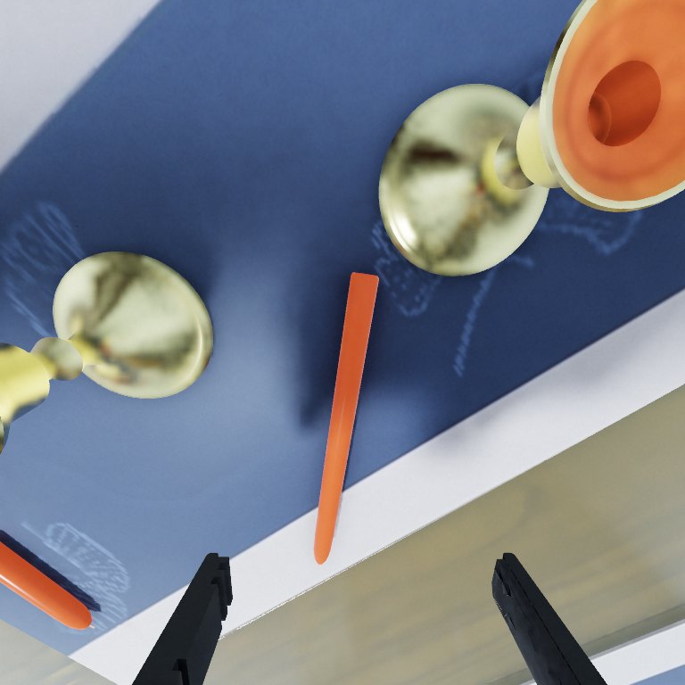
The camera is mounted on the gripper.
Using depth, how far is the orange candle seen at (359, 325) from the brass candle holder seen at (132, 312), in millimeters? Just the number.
89
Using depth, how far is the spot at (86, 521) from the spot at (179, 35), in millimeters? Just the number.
233
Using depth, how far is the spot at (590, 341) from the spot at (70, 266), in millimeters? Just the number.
233
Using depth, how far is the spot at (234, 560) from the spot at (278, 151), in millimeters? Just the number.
218
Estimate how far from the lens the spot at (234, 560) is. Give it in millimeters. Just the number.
168
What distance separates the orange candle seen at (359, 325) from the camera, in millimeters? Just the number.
114
